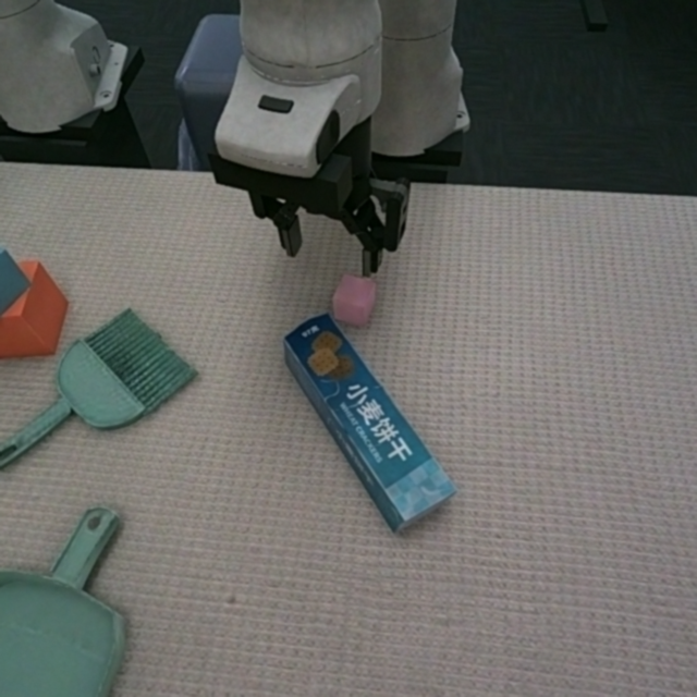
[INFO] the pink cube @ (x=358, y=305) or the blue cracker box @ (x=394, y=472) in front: the blue cracker box
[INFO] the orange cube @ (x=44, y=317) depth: 22.1 inches
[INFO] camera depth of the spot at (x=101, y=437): 20.7 inches
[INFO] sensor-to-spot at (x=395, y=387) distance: 21.6 inches
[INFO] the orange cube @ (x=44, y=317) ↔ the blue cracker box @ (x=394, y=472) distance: 15.2 inches
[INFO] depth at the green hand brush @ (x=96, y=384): 21.6 inches
